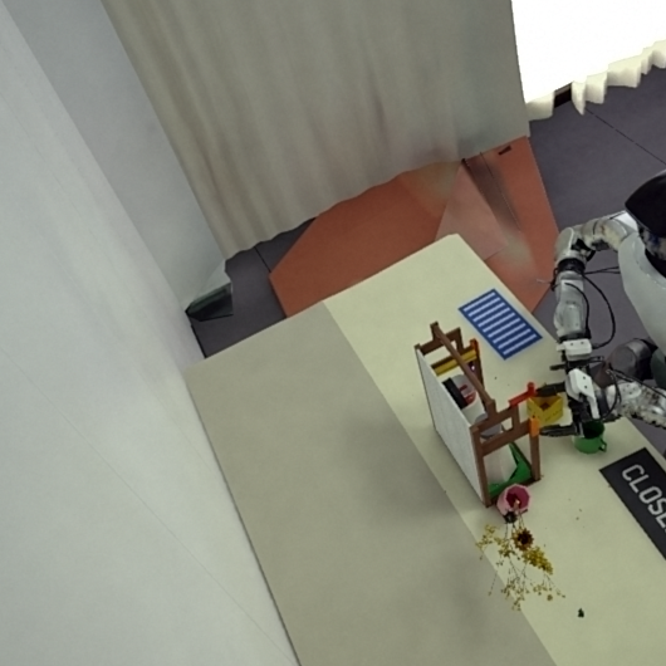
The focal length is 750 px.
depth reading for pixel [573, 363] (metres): 1.50
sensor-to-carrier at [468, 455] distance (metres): 1.36
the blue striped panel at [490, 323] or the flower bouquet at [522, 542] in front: flower bouquet
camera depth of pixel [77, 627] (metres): 0.50
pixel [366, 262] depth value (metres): 3.04
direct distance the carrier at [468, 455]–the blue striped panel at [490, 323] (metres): 0.45
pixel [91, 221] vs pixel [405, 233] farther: pixel [405, 233]
